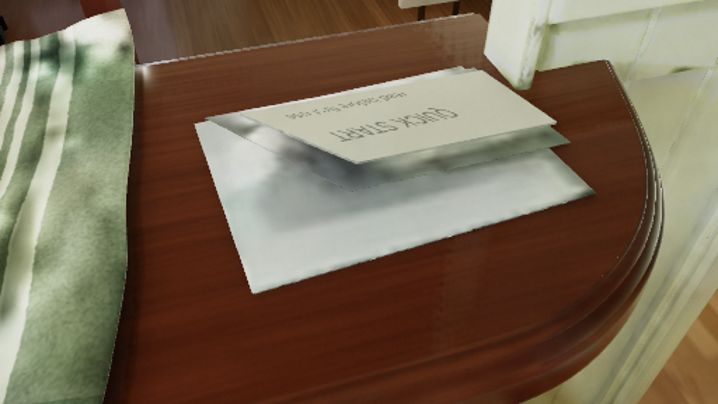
The distance from point (487, 307) to the papers near (478, 135) is 11.1 cm.
In camera coordinates, point (581, 284) has a depth of 26.2 cm.
Ranking point (104, 192) and point (166, 103) by depth, the farther comes out as point (166, 103).
The image puts the papers near (478, 135) at a depth of 32.7 cm.
From the lens, point (44, 94) is about 34.9 cm away.
Point (487, 307) appears at a camera distance of 25.4 cm.
